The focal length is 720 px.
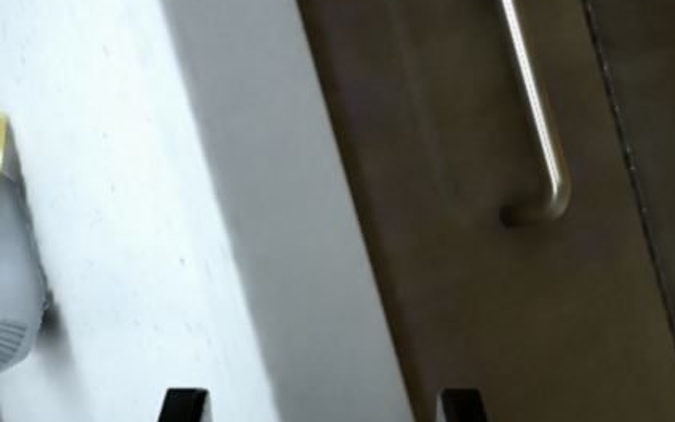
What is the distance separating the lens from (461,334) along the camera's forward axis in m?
0.24

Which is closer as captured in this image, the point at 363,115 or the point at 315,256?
the point at 315,256

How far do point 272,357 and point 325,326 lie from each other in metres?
0.02

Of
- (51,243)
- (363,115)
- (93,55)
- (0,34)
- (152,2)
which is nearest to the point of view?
(152,2)

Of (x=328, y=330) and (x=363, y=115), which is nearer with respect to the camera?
(x=328, y=330)

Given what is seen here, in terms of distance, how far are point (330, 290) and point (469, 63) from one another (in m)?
0.12

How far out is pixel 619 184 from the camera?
0.29 metres

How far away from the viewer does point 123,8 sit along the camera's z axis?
0.571 ft

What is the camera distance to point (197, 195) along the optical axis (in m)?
0.17

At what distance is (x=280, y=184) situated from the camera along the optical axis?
0.565 ft

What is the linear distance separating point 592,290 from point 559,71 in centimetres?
8.6

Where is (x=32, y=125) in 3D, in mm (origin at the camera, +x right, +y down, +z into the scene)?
(-119, -34, 280)

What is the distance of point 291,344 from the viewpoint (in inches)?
6.71

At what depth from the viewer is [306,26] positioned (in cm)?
21.7

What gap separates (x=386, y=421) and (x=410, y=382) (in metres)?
0.04

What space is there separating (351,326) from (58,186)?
148 mm

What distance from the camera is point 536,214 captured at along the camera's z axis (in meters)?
0.24

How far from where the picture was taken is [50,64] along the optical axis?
238 millimetres

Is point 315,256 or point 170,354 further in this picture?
point 170,354

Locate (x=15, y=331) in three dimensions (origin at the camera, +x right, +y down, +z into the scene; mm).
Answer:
(-142, 53, 320)

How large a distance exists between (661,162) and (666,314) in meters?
0.07

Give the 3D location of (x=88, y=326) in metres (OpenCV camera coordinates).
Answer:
(-0.100, 0.046, 0.291)

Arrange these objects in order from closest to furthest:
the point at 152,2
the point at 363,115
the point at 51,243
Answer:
the point at 152,2 < the point at 363,115 < the point at 51,243
